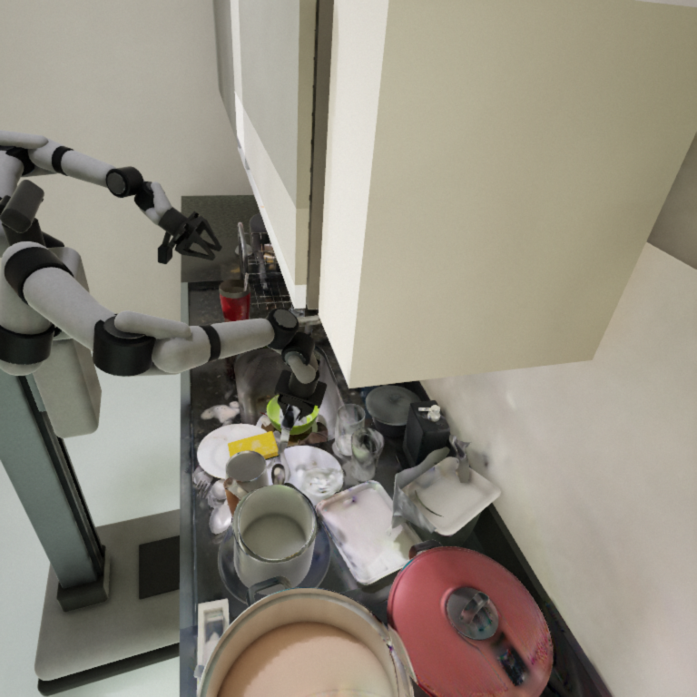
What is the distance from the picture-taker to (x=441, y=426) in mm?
1102

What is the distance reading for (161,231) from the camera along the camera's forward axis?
261.4cm

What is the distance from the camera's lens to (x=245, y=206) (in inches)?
97.70

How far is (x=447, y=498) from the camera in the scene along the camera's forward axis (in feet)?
3.166

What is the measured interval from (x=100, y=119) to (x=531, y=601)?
8.234ft

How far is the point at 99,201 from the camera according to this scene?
96.38 inches

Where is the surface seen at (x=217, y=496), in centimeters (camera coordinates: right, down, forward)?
(-28.4, 32.1, 106.3)

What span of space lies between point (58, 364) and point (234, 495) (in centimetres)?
47.0

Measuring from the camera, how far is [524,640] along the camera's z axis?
0.689m

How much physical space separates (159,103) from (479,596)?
2.413m

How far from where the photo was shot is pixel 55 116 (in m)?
2.197

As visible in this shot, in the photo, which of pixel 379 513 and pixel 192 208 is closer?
pixel 379 513

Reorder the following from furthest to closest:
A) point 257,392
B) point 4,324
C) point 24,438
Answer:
1. point 257,392
2. point 24,438
3. point 4,324

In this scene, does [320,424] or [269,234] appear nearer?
[269,234]

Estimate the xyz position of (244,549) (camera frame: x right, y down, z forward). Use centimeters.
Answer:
(-18.0, 34.8, 85.0)

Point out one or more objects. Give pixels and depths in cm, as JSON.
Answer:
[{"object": "white tray", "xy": [439, 491], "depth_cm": 98.0}, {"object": "grey metal jug", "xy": [278, 515], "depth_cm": 99.2}, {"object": "wire dish rack", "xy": [245, 260], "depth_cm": 154.0}]

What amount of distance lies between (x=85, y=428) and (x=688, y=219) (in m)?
1.207

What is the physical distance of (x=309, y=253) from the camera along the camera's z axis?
0.695m
